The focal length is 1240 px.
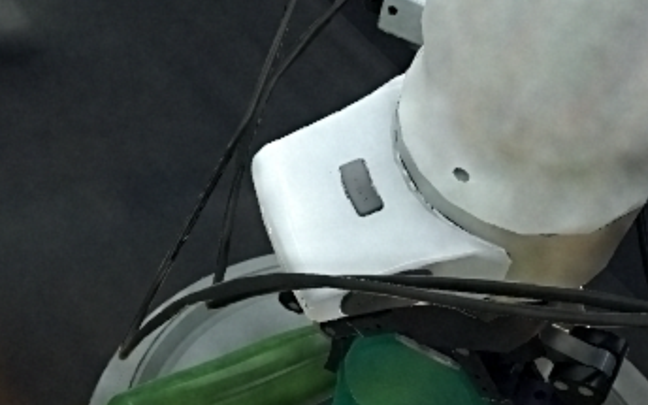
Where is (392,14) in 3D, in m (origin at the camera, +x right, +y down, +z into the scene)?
(0.027, -0.075, 0.504)

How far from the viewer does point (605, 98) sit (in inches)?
13.32

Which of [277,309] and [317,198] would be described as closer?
[317,198]

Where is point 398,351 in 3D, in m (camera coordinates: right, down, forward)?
(0.037, 0.075, 0.631)

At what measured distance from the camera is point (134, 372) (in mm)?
672

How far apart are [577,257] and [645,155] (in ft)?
0.177

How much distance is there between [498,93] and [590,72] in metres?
0.029

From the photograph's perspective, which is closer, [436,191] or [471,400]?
[436,191]

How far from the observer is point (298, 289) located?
15.64 inches

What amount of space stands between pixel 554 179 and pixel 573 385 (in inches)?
6.11

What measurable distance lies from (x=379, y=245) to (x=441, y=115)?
5.0 cm

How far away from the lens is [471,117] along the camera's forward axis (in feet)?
1.198

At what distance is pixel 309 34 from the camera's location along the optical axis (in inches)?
19.68

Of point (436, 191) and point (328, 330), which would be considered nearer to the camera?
point (436, 191)

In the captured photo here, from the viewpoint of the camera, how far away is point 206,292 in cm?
41.2

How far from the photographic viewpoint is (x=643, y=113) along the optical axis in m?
0.345

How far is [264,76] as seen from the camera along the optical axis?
0.490m
